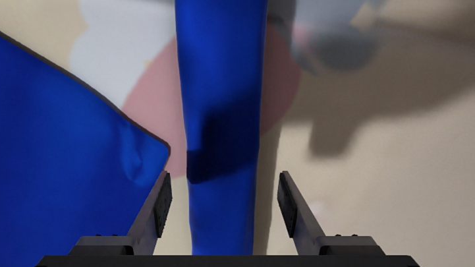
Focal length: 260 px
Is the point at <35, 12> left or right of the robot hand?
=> left
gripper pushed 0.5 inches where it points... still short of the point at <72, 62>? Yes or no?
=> yes
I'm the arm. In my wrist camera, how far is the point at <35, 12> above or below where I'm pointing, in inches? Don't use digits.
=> five inches up
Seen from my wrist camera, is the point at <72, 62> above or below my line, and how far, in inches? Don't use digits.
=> three inches up
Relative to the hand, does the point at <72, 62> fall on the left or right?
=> left
